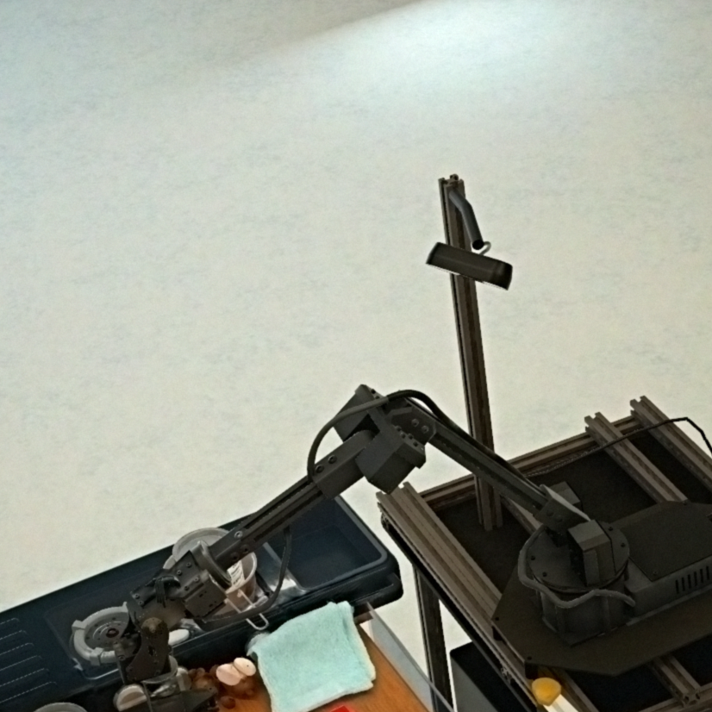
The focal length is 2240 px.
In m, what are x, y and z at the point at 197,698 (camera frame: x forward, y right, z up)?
(2.090, -0.148, -0.321)

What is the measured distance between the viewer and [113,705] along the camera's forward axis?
7.225 ft

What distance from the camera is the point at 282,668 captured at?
86.77 inches

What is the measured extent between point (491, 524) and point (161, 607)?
55.0 cm

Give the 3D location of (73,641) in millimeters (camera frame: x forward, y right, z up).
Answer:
(2252, -285, -289)

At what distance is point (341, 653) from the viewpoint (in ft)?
7.31

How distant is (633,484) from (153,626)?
27.38 inches

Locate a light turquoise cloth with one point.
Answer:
(304,669)

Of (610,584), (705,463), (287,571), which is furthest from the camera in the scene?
(705,463)

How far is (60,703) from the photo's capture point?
2.15 m

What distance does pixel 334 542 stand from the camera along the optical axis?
2389mm

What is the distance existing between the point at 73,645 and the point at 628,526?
1.876 feet

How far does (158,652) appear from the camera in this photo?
2030 millimetres

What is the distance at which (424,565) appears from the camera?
2.38 m

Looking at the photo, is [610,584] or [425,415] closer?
[425,415]

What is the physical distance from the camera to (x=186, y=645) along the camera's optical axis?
222.3 centimetres

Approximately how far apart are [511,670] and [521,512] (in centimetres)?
24.1

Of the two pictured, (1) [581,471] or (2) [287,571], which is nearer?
(2) [287,571]
